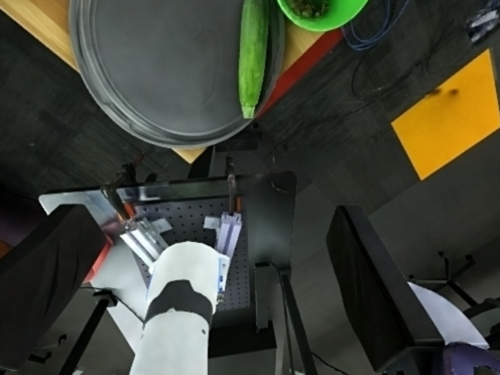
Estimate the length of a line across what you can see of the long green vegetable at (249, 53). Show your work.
Physical size ≈ 4.3 cm
Opposite edges: (240, 53), (265, 54)
Apparent size = √((265 − 240)² + (54 − 53)²) = 25 px
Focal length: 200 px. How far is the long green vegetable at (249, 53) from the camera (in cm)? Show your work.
Distance = focal length × physical size / apparent size = 200 × 4.3 / 25 = 34.4 cm
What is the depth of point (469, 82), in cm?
120.4
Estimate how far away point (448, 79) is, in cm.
118.1
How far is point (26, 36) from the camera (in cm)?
88.5
